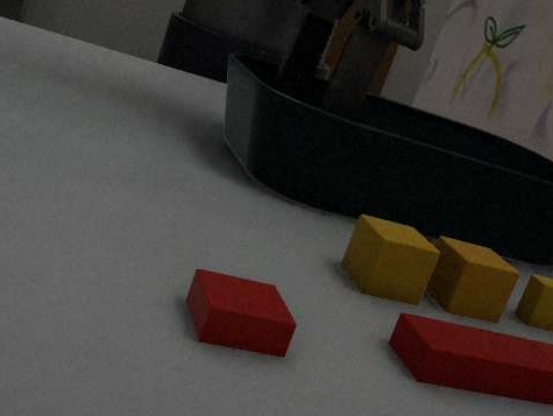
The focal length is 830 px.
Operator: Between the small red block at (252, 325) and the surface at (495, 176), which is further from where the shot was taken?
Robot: the surface at (495, 176)
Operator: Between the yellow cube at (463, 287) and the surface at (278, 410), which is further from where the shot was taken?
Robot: the yellow cube at (463, 287)
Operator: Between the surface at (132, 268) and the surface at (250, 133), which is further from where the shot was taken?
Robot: the surface at (250, 133)
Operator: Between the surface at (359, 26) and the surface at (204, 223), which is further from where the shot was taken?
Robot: the surface at (359, 26)
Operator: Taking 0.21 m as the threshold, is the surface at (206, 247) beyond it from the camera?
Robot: yes
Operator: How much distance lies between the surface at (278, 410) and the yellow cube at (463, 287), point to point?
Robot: 0.154 m
